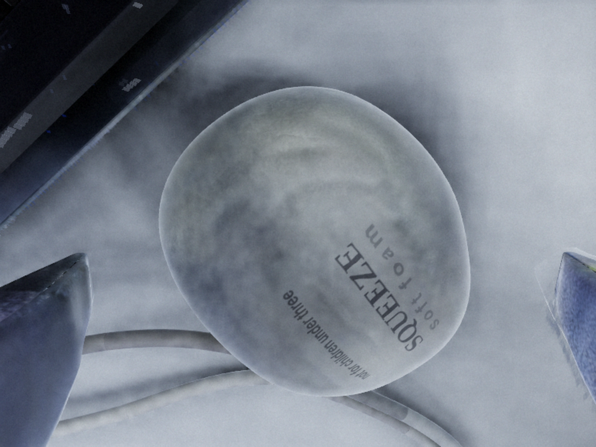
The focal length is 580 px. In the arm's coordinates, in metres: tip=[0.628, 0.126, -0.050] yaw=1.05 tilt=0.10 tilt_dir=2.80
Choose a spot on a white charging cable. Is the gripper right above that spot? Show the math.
White charging cable: at (76, 426)
Going straight down, the gripper lands at: (321, 211)
Offset right in the image ≈ -0.067 m
Offset up in the image ≈ -0.060 m
Image right, in the arm's axes = (cos(yaw), sin(yaw)) = (cos(1.05), sin(1.05)) = (0.498, 0.867)
Image up, in the arm's axes = (-sin(yaw), cos(yaw)) = (-0.867, 0.498)
Move = offset right · image right + offset up · image up = -0.067 · (0.498, 0.867) + (-0.060) · (-0.867, 0.498) = (0.019, -0.088) m
Goal = tip + move = (0.628, 0.126) + (0.019, -0.088) = (0.647, 0.038) m
Distance to move = √(0.019² + (-0.088)²) = 0.090 m
Lined up (within 0.02 m)? 0.090 ≥ 0.02, so no
